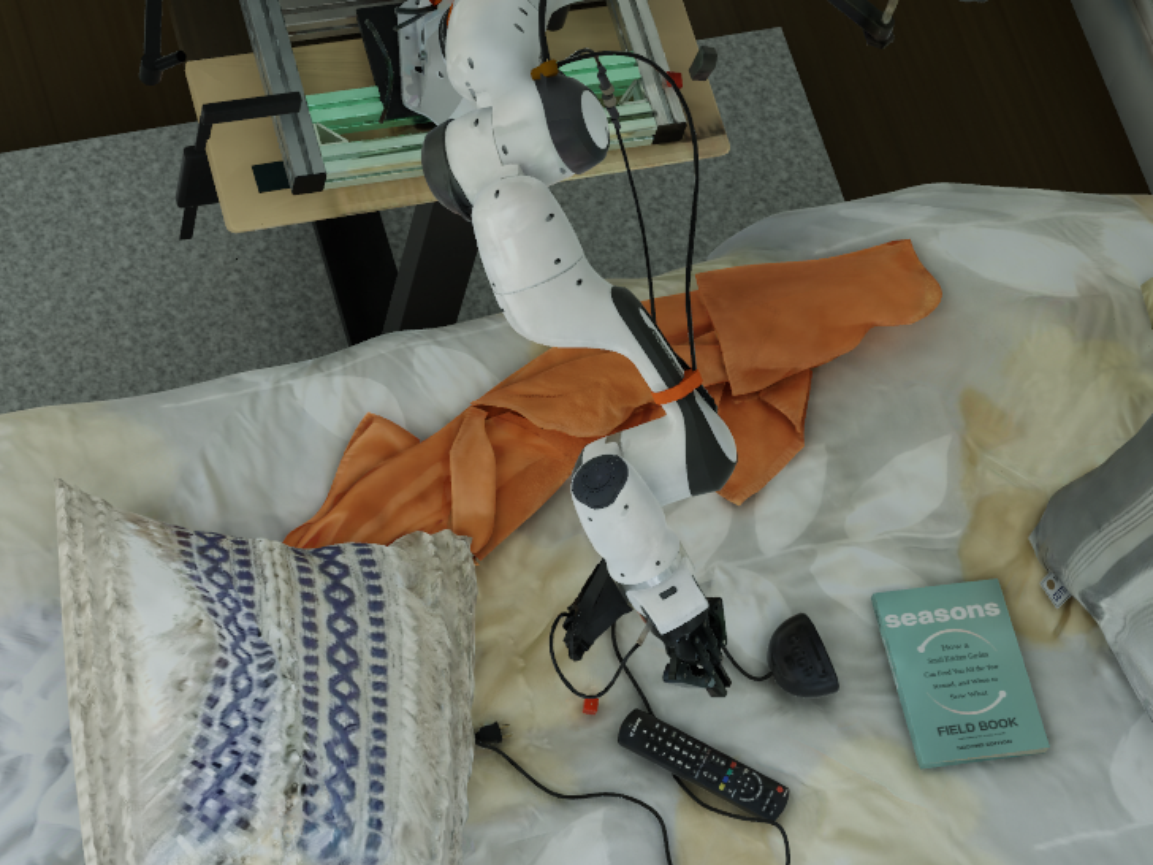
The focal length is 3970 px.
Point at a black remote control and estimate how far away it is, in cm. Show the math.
Location: (727, 781)
Opposite edges: (622, 723), (783, 808)
Size in the image = sqrt((783 - 622)^2 + (808 - 723)^2) = 182 px
Physical size ≈ 21.5 cm
Depth = focal length * physical size / size in the image = 3970 * 21.5 / 182 = 469.0 cm
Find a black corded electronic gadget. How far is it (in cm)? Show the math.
Location: (802, 661)
Opposite edges: (780, 624), (816, 696)
Size in the image = sqrt((816 - 780)^2 + (696 - 624)^2) = 80 px
Physical size ≈ 9.7 cm
Depth = focal length * physical size / size in the image = 3970 * 9.7 / 80 = 481.4 cm
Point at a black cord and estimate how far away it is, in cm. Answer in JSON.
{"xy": [483, 735], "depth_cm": 467.5}
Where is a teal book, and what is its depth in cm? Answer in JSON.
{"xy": [943, 669], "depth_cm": 477.8}
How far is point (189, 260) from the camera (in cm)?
568.4
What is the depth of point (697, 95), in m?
5.063
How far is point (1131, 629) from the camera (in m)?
4.765
